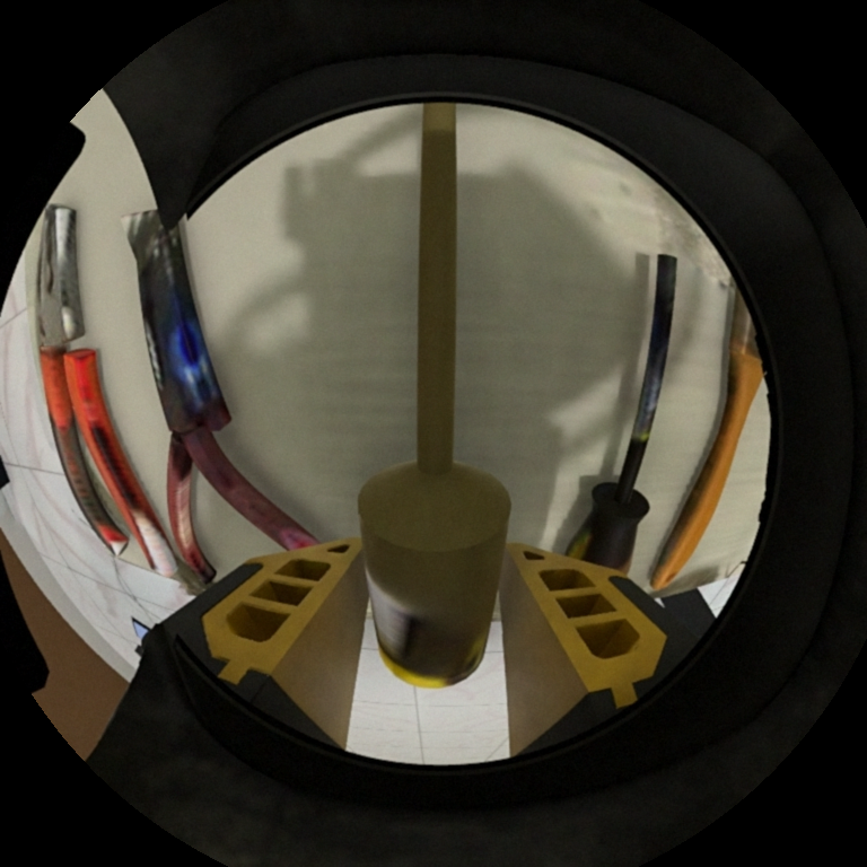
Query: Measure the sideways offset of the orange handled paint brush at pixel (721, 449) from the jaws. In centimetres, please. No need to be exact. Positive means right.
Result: 11
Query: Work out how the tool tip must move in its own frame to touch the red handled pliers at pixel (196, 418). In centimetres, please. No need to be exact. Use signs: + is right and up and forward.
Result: (-8, 4, 1)
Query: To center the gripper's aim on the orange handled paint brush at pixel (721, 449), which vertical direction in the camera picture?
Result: up
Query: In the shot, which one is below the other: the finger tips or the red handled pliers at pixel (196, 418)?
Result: the finger tips
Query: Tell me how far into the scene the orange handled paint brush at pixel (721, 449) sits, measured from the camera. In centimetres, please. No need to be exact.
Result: 9
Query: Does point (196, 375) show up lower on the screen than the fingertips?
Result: no
